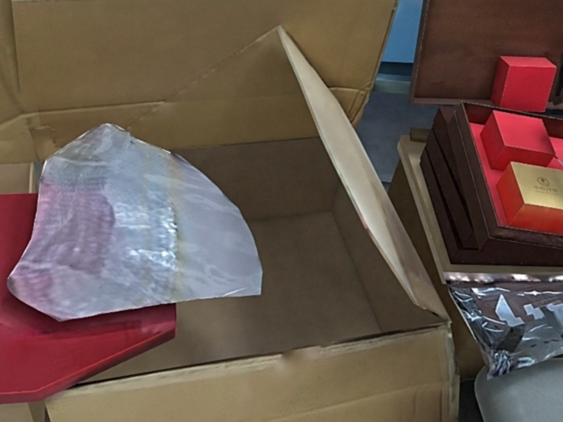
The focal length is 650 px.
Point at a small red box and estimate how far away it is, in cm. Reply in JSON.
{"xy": [524, 93], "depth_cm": 109.8}
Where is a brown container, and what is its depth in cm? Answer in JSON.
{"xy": [504, 244], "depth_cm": 86.3}
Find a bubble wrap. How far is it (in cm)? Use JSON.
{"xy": [153, 206], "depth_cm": 94.8}
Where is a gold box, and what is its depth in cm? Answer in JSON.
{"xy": [547, 198], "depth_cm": 87.4}
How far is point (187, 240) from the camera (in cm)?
92.3
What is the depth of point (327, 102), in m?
1.062
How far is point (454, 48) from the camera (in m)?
1.106
